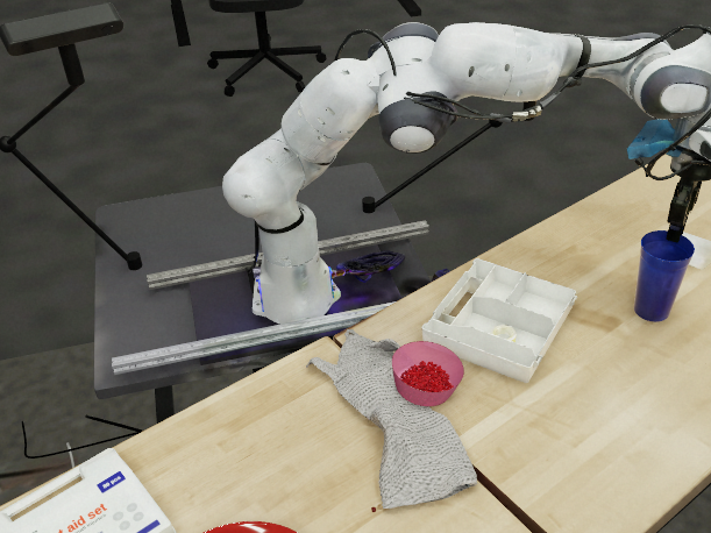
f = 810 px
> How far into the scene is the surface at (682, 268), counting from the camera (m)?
1.35 m
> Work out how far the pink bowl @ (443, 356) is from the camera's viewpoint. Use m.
1.35 m
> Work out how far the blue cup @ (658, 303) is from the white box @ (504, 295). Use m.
0.28 m
